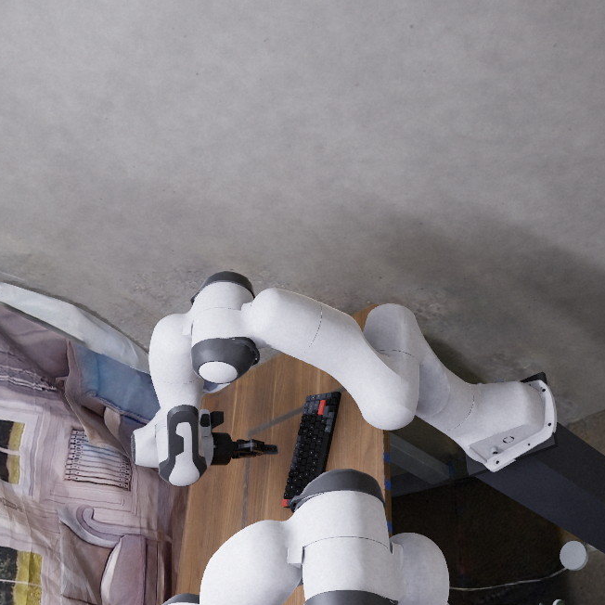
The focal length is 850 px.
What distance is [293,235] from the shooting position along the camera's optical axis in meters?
2.098

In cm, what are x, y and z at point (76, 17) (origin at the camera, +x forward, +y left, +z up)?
(163.3, 43.2, 54.6)

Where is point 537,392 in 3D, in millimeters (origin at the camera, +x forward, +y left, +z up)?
(1742, -478, -184)

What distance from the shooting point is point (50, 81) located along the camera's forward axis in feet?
5.771

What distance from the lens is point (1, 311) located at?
7.423 feet

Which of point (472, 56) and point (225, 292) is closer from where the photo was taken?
point (225, 292)

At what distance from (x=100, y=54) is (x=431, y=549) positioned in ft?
3.813

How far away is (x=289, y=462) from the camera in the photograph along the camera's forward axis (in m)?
2.230

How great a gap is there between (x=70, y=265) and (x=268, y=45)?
89.4 centimetres

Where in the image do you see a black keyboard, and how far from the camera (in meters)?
(307,469), 2.137 meters

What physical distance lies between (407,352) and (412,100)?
531 millimetres

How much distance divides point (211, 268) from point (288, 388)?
0.419 m

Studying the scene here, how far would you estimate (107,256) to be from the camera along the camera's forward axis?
2205mm

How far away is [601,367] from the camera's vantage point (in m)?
2.475

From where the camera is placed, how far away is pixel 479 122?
1.785 meters

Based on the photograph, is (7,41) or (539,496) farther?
(539,496)

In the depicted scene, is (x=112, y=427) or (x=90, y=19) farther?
(x=112, y=427)

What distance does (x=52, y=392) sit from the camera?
224.7 centimetres
